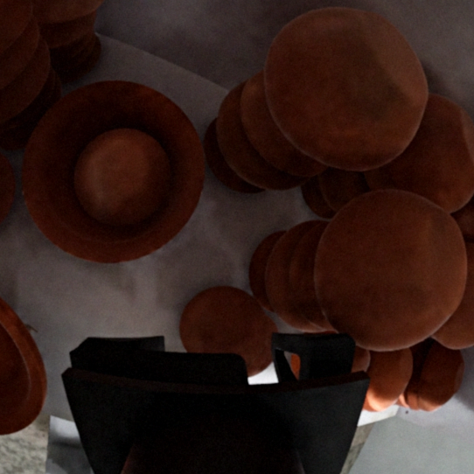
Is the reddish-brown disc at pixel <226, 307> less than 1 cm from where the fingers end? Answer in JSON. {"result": false}
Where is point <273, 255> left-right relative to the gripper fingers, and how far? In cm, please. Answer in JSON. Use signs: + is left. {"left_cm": -4}
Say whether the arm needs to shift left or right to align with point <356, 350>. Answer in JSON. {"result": "right"}
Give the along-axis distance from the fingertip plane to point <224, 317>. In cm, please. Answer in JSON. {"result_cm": 1}
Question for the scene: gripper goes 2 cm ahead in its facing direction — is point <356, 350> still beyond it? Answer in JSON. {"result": true}
